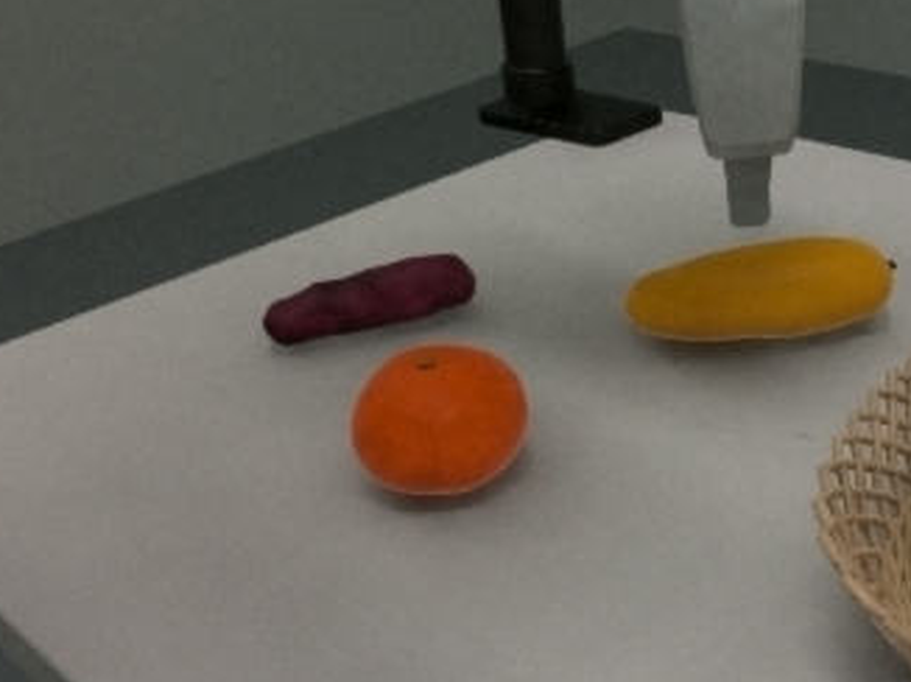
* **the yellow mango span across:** 46 millimetres.
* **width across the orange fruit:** 72 millimetres.
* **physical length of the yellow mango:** 128 millimetres.
